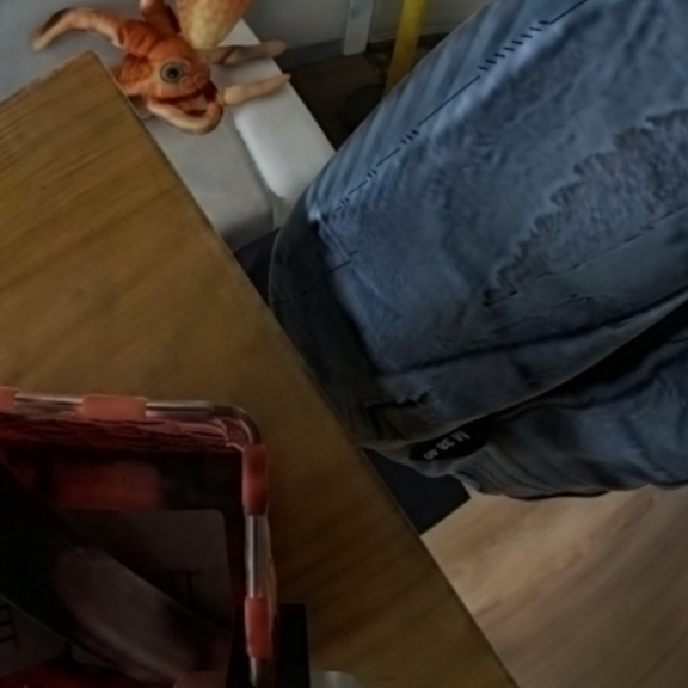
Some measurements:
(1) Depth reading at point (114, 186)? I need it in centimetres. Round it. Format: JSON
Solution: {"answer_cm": 18}
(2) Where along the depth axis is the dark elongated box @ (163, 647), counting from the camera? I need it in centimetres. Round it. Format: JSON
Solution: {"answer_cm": 11}
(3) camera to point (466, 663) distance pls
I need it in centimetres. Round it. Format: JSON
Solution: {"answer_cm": 16}
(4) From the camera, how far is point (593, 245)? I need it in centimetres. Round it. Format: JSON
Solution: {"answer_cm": 9}
